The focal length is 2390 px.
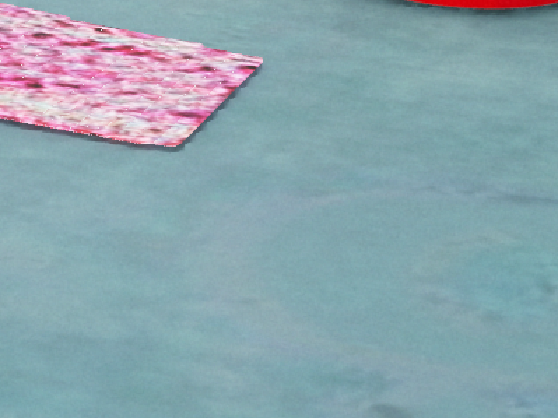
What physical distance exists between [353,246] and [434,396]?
86 millimetres

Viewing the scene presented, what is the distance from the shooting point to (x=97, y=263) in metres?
0.620

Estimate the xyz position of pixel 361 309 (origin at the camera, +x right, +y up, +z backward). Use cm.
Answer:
(2.1, -2.5, -60.4)

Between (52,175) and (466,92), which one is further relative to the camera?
(466,92)

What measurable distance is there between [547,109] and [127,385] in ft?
0.765

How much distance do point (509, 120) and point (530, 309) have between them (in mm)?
135

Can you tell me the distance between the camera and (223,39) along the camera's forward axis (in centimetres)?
78.9

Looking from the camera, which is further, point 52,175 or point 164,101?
point 164,101

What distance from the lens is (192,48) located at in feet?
2.540

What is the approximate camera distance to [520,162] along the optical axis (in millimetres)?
703

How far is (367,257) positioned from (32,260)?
8.8 centimetres

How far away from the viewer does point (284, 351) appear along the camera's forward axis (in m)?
0.580

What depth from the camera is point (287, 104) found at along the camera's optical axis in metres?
0.737

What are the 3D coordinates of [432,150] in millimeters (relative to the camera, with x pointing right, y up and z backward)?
(45, 17, -708)

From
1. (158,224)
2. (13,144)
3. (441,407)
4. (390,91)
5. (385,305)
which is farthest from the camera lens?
(390,91)

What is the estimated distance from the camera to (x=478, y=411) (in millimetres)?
557

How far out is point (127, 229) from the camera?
641mm
